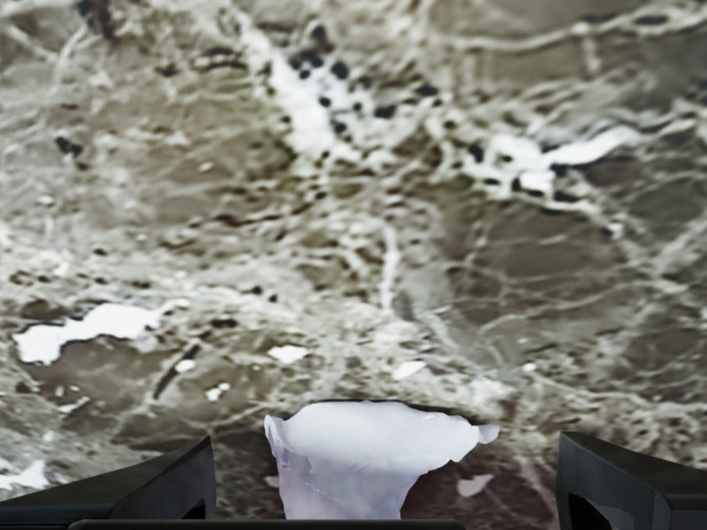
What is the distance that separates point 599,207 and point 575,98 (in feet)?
0.077

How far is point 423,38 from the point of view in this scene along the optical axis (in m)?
0.179

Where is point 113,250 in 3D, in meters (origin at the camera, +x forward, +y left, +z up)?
(0.196, 0.048, 0.003)

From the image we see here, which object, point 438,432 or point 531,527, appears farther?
point 531,527

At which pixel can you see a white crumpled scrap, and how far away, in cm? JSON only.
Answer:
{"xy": [319, 453], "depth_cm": 19.5}

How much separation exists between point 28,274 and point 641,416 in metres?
0.135

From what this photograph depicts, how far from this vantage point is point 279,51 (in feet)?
0.588

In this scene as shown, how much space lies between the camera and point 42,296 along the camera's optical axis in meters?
0.200

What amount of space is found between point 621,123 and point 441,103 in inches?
1.38

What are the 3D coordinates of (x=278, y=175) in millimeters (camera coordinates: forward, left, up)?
(190, 15, 17)

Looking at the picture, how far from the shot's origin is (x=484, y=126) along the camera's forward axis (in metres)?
0.186

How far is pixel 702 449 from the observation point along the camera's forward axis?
0.725 ft

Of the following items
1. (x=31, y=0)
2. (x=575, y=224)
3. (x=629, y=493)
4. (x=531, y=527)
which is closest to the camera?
(x=629, y=493)

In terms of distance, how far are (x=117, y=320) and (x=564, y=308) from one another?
9.3 cm

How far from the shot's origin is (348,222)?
7.65 inches

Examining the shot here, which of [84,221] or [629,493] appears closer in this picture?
[629,493]

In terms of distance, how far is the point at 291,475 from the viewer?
0.216 m

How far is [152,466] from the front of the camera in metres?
0.168
